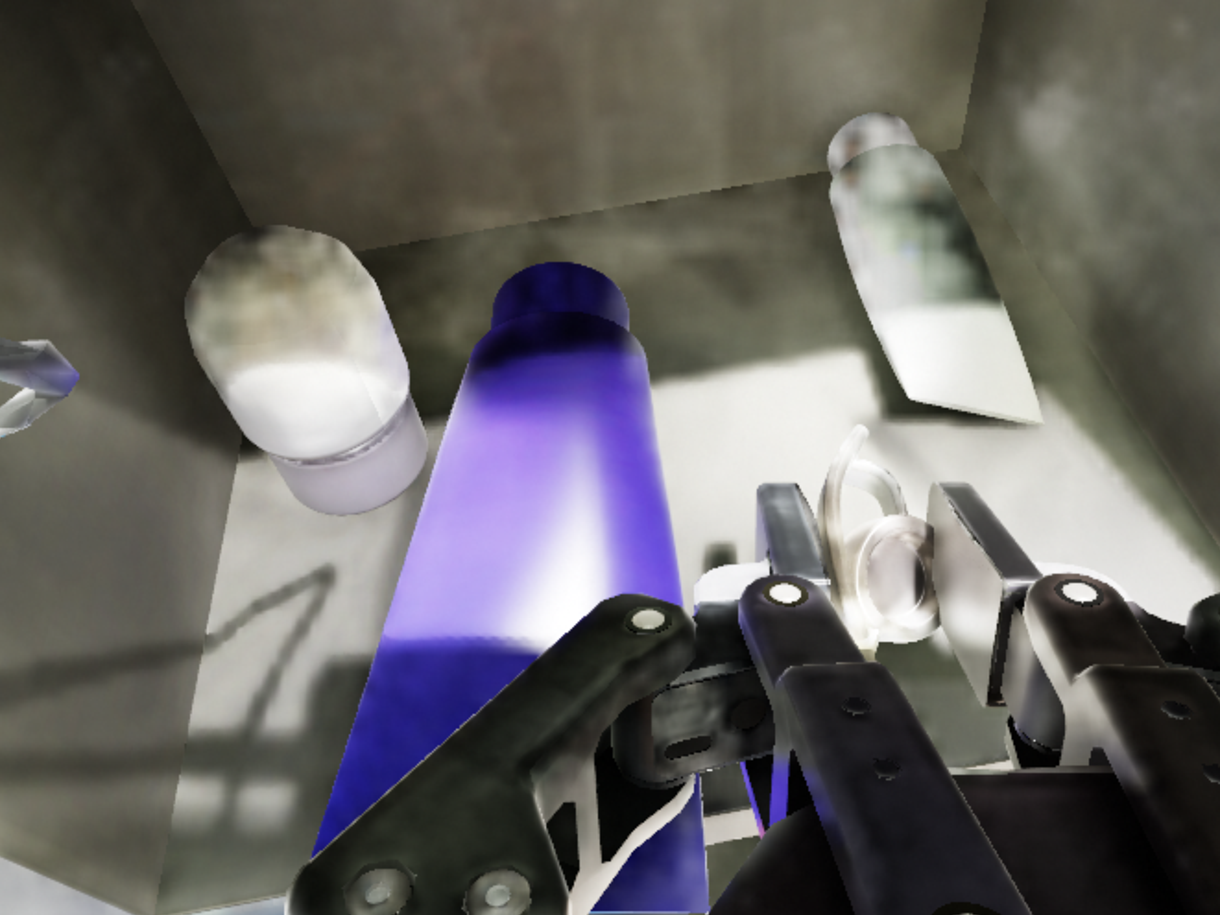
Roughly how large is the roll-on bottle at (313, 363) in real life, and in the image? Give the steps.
Physical size ≈ 7.4 cm
Opposite edges: (232, 236), (398, 497)
Apparent size = √((398 - 232)² + (497 - 236)²) = 309 px
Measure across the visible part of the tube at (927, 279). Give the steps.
Physical size ≈ 3.6 cm
Opposite edges: (863, 305), (983, 257)
Apparent size = √((983 - 863)² + (305 - 257)²) = 129 px
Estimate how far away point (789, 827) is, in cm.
9.0
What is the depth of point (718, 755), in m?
0.12
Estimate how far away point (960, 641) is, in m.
0.15
